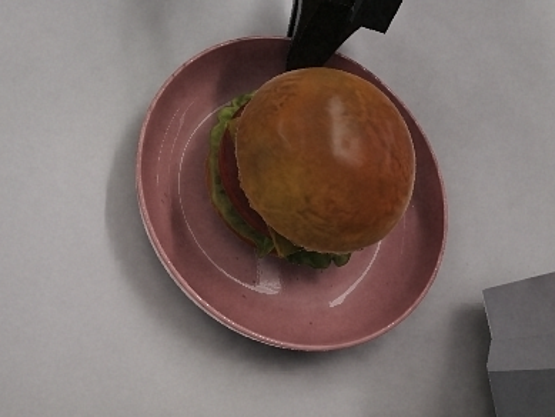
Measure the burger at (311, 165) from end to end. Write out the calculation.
Physical size ≈ 11.5 cm
Edge pixels: (225, 224), (397, 109)
Apparent size = sqrt((397 - 225)^2 + (224 - 109)^2) = 207 px
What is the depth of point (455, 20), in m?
0.467
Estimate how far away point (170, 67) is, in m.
0.361
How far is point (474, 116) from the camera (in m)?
0.423
